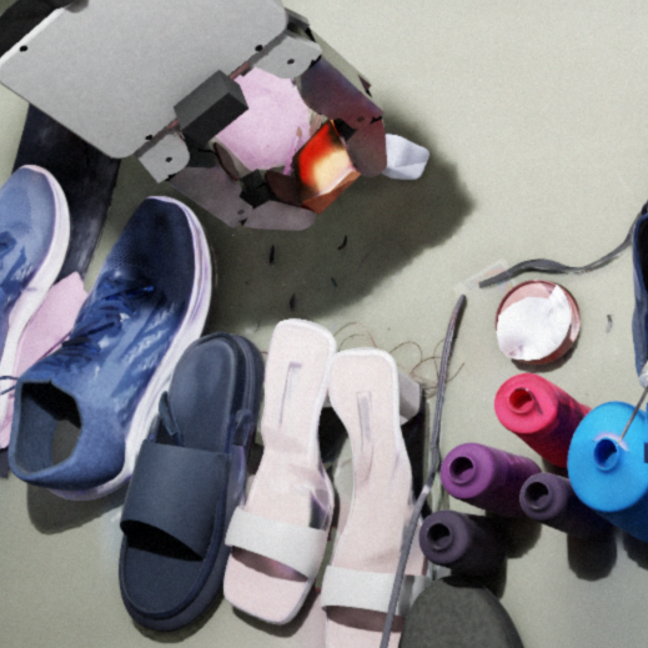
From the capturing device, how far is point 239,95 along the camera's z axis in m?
1.087

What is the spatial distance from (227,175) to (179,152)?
1.85 inches

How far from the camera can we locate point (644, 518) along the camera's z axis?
1124mm

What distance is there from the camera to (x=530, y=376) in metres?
1.157

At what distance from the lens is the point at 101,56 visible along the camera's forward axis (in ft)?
3.443

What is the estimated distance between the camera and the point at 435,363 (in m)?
1.301

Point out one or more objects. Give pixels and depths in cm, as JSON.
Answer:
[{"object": "dark sandal", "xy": [167, 491], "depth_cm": 130.0}, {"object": "blue sneakers", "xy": [167, 301], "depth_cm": 137.9}, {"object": "heeled sandal", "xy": [296, 476], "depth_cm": 130.6}]

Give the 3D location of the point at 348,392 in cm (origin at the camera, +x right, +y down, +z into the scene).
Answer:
(1.8, 5.0, 125.0)

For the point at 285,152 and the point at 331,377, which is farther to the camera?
the point at 285,152

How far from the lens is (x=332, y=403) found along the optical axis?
125.4 cm

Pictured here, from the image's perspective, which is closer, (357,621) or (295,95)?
(357,621)

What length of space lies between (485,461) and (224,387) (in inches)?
10.60

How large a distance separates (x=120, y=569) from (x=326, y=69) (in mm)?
466

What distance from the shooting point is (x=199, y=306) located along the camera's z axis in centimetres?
139.4

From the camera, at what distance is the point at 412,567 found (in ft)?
4.118

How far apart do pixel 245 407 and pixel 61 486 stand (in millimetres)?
162

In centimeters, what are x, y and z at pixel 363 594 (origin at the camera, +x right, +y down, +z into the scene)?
(2.8, 19.5, 123.1)
